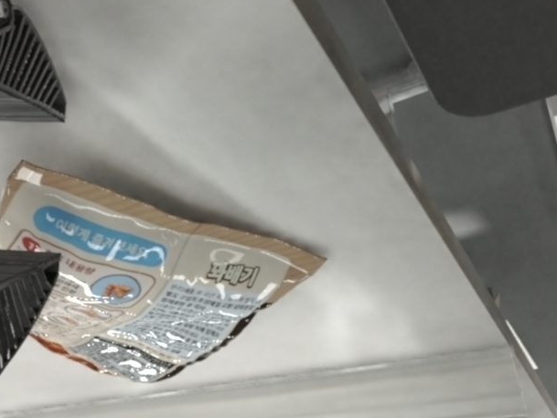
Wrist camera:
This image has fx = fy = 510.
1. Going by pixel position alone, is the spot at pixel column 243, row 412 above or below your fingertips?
Below
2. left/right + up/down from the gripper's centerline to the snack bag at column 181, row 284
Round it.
Right 0.04 m; down 0.05 m
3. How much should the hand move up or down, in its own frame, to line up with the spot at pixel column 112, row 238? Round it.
Down 0.02 m
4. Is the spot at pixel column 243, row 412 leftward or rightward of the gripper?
Right
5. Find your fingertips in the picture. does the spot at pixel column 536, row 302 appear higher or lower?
Lower
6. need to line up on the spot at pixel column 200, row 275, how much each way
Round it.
Right 0.05 m; down 0.04 m
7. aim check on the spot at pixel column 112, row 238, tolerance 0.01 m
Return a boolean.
False
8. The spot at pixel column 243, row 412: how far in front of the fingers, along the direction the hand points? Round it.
0.30 m
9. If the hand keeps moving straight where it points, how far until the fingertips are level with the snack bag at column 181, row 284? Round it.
0.07 m
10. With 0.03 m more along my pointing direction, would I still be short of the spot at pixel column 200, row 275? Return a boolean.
True
